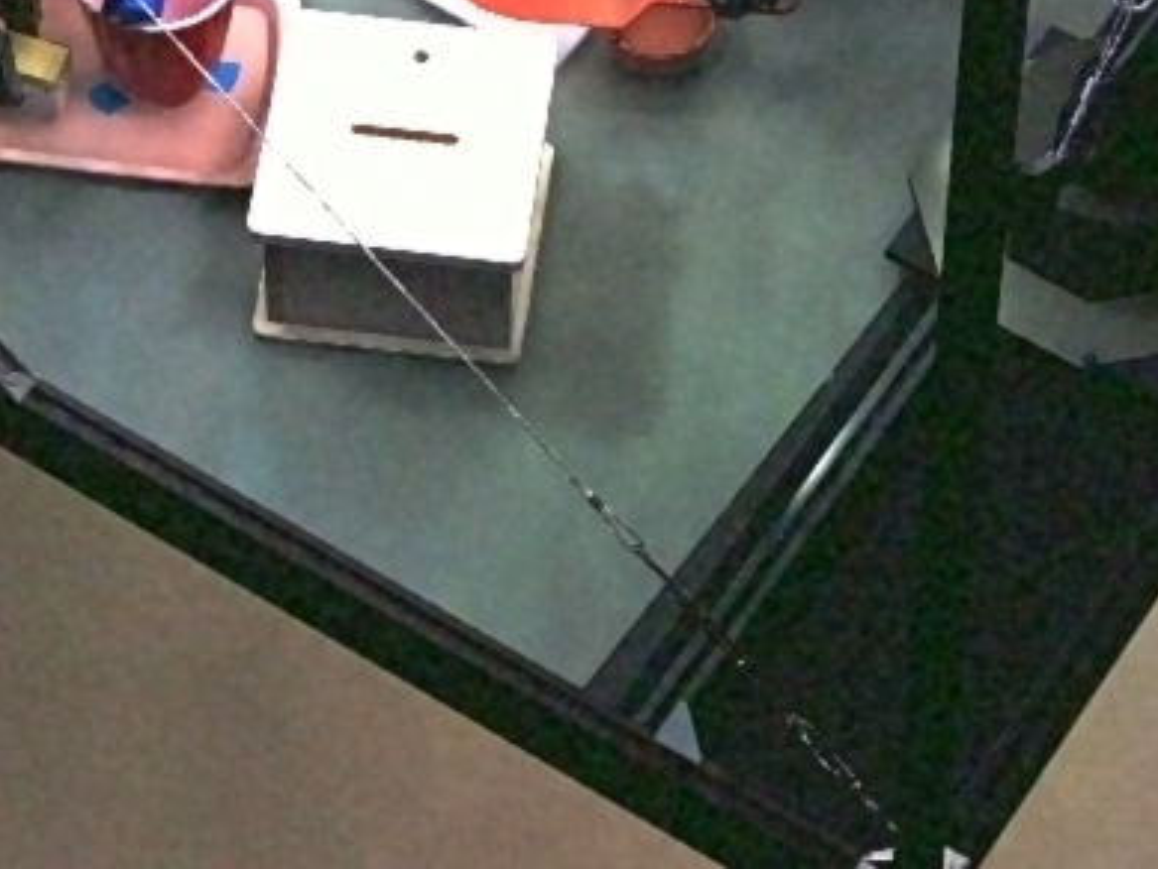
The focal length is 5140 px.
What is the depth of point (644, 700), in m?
2.731
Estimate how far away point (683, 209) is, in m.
2.900
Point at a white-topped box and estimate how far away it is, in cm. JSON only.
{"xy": [433, 99], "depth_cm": 281.3}
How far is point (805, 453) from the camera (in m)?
2.811
